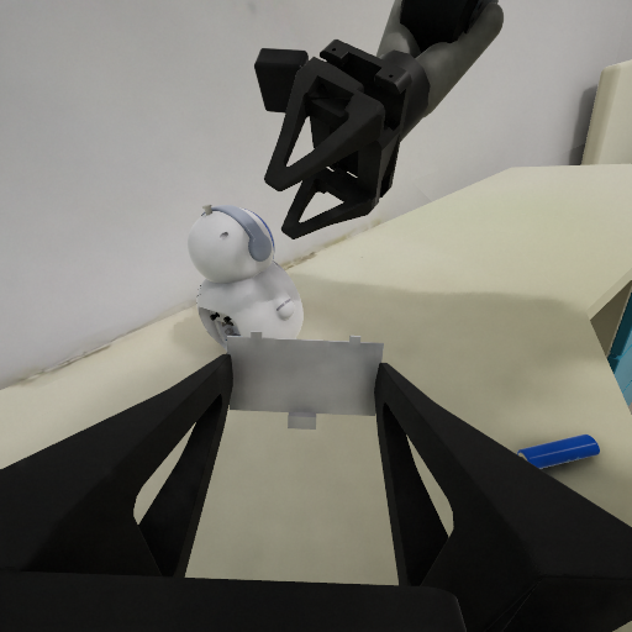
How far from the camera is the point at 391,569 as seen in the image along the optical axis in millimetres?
189

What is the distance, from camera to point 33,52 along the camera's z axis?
0.372 m

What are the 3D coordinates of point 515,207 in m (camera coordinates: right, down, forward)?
(0.424, -0.230, 0.661)

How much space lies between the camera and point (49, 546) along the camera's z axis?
0.039 m

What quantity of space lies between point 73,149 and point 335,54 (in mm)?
408

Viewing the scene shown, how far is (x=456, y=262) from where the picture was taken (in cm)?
50.9

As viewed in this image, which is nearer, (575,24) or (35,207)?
(35,207)

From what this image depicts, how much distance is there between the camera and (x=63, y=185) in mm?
426

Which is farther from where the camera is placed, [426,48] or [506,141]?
[506,141]

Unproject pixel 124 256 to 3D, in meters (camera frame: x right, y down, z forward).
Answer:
(-0.305, -0.095, 0.493)

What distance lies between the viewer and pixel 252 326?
0.325 meters

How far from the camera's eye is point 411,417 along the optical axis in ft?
0.262

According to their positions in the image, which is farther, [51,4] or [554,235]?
[554,235]

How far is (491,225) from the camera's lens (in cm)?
60.8

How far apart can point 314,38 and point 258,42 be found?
0.349 ft

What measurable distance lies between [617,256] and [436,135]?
50.1 centimetres

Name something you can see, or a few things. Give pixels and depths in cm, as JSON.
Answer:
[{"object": "blue battery", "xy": [586, 443], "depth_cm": 21.3}, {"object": "grey battery cover", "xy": [290, 377], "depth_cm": 11.8}, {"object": "rounded plastic gadget", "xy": [237, 300], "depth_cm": 32.1}]

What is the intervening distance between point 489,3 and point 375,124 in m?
0.135
